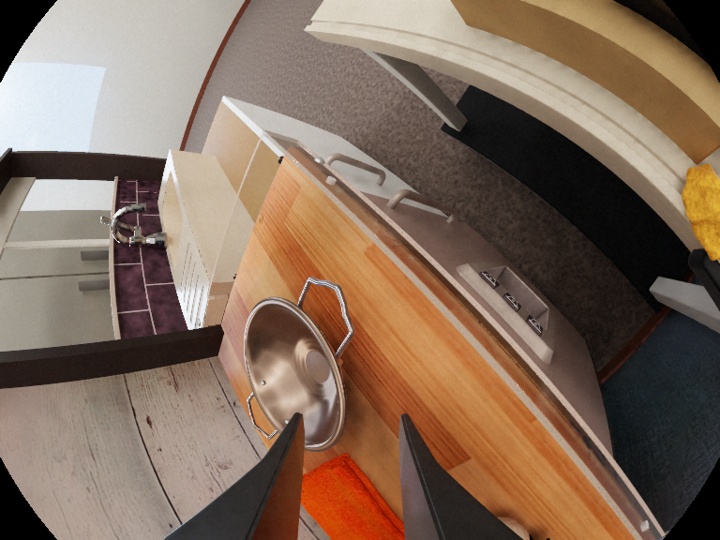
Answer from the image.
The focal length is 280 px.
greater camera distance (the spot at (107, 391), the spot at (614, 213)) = the spot at (614, 213)
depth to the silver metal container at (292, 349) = 190 millimetres
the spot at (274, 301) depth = 156 millimetres
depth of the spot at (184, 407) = 229 millimetres
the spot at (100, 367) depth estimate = 181 millimetres
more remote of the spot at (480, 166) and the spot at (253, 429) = the spot at (480, 166)
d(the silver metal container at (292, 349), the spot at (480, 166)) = 554 millimetres
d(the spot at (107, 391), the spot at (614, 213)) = 710 millimetres
